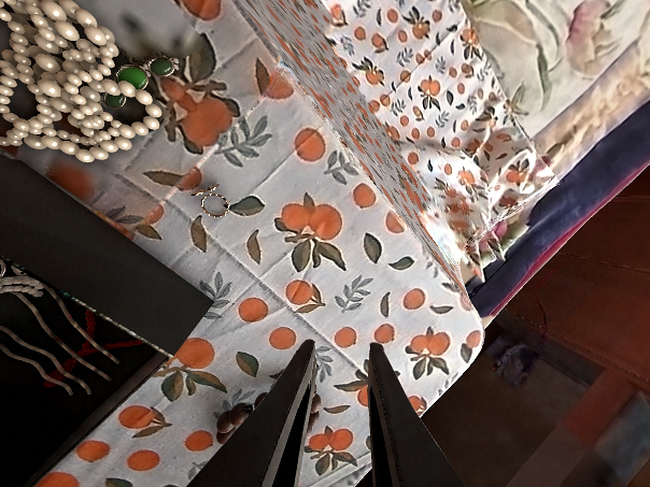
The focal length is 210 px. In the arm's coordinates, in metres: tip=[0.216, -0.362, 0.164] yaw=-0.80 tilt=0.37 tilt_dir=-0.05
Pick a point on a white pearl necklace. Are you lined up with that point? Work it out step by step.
White pearl necklace: at (18, 47)
Going straight down, the gripper lands at: (318, 277)
Error right in the image: about -0.148 m
Error up in the image: about 0.134 m
Image right, in the arm's axes = (cos(yaw), sin(yaw)) = (cos(-0.80), sin(-0.80)) = (0.697, -0.717)
Image up, in the arm's axes = (-sin(yaw), cos(yaw)) = (0.717, 0.697)
Move = error right * image right + error up * image up = -0.148 * (0.697, -0.717) + 0.134 * (0.717, 0.697) = (-0.007, 0.200) m
Goal = tip + move = (0.216, -0.362) + (-0.007, 0.200) = (0.209, -0.162) m
Distance to move = sqrt((-0.007)^2 + 0.200^2) = 0.200 m
Lined up (within 0.02 m)? 0.200 >= 0.02, so no
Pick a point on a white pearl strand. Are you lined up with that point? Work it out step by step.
White pearl strand: at (71, 147)
Going straight down, the gripper lands at: (318, 277)
Error right in the image: about -0.141 m
Error up in the image: about 0.089 m
Image right, in the arm's axes = (cos(yaw), sin(yaw)) = (cos(-0.80), sin(-0.80)) = (0.697, -0.717)
Image up, in the arm's axes = (-sin(yaw), cos(yaw)) = (0.717, 0.697)
Move = error right * image right + error up * image up = -0.141 * (0.697, -0.717) + 0.089 * (0.717, 0.697) = (-0.034, 0.163) m
Goal = tip + move = (0.216, -0.362) + (-0.034, 0.163) = (0.182, -0.199) m
Distance to move = sqrt((-0.034)^2 + 0.163^2) = 0.167 m
Lined up (within 0.02 m)? 0.167 >= 0.02, so no
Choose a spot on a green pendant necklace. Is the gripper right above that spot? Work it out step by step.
Green pendant necklace: at (138, 73)
Going straight down, the gripper lands at: (318, 277)
Error right in the image: about -0.102 m
Error up in the image: about 0.131 m
Image right, in the arm's axes = (cos(yaw), sin(yaw)) = (cos(-0.80), sin(-0.80)) = (0.697, -0.717)
Image up, in the arm's axes = (-sin(yaw), cos(yaw)) = (0.717, 0.697)
Move = error right * image right + error up * image up = -0.102 * (0.697, -0.717) + 0.131 * (0.717, 0.697) = (0.023, 0.164) m
Goal = tip + move = (0.216, -0.362) + (0.023, 0.164) = (0.239, -0.198) m
Distance to move = sqrt(0.023^2 + 0.164^2) = 0.166 m
Lined up (within 0.02 m)? 0.166 >= 0.02, so no
